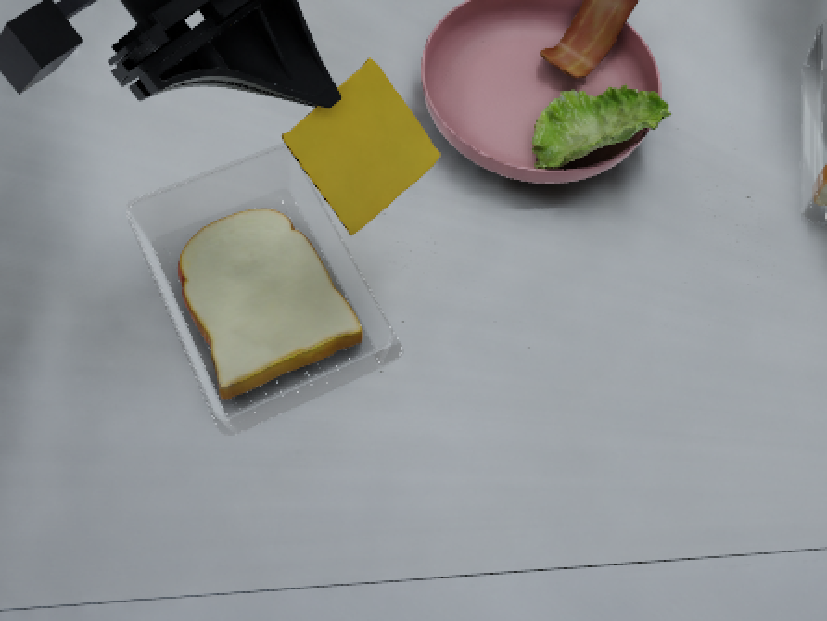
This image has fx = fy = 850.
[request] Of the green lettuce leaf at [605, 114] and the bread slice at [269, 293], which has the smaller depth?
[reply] the bread slice
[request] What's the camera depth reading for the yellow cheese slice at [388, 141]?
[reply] approx. 56.0 cm
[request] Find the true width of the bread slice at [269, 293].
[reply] approx. 10.3 cm
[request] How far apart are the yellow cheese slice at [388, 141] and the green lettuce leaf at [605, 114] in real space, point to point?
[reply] approx. 25.6 cm
